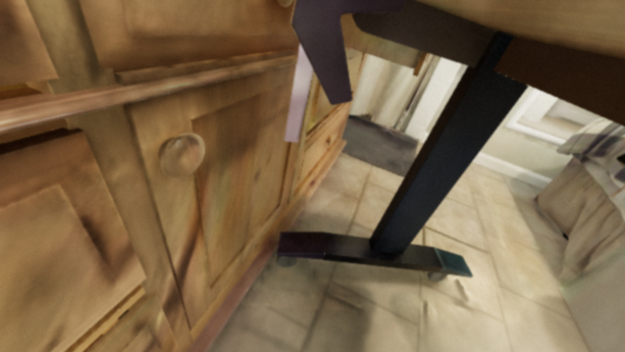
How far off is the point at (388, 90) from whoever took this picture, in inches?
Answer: 57.2 inches from the camera.
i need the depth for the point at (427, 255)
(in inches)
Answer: Roughly 26.1 inches from the viewpoint.
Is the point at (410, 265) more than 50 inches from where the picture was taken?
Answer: No.
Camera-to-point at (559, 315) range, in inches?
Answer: Its depth is about 29.0 inches.
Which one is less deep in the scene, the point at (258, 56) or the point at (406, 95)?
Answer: It looks like the point at (258, 56) is nearer.
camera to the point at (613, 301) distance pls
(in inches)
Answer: It's 25.3 inches away.
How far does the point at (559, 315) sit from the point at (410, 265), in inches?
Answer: Approximately 26.3 inches.
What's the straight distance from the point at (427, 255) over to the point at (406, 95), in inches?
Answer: About 44.5 inches apart.
